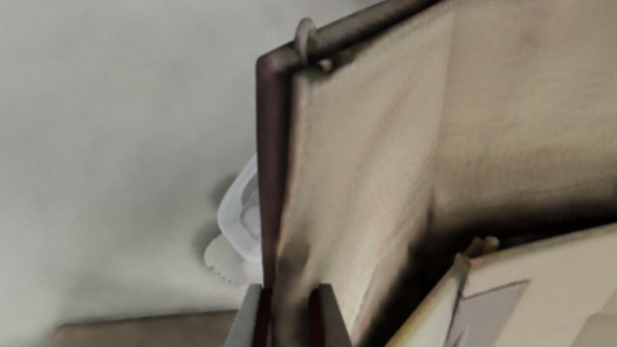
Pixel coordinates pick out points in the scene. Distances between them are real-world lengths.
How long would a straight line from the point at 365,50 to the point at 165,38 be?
The distance from the point at 365,50 to the point at 165,38 is 276 millimetres.
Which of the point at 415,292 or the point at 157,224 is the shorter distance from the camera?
For the point at 415,292 versus the point at 157,224, closer to the camera is the point at 415,292.
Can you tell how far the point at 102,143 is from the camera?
The camera is separated from the point at 102,143 by 380 millimetres.
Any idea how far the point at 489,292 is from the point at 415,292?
distance from the point at 489,292 to the point at 415,292 is roughly 35 millimetres
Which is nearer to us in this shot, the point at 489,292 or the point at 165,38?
Between the point at 489,292 and the point at 165,38, the one more in the foreground is the point at 489,292.
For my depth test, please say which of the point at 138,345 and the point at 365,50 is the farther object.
Of the point at 138,345 and the point at 365,50, the more remote from the camera is the point at 138,345.
